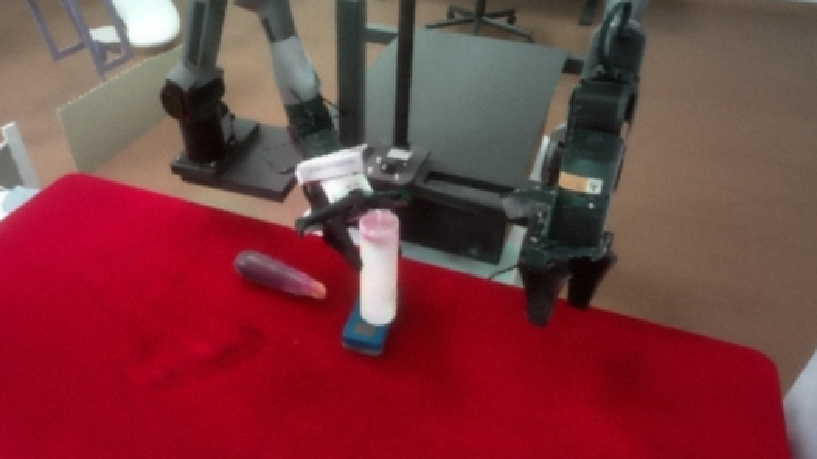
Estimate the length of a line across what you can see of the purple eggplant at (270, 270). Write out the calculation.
Real size ≈ 15.1 cm
Edges: (235, 258), (326, 290)
Apparent size = √((326 − 235)² + (290 − 258)²) = 96 px
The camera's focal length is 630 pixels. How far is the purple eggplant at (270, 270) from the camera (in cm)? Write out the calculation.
Depth = focal length × real size ÷ apparent size = 630 × 15.1 ÷ 96 = 99.1 cm
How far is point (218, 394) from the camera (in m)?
0.798
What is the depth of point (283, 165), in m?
1.124
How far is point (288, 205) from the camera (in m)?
2.368
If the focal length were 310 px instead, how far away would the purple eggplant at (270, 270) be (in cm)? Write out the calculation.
Depth = focal length × real size ÷ apparent size = 310 × 15.1 ÷ 96 = 48.8 cm
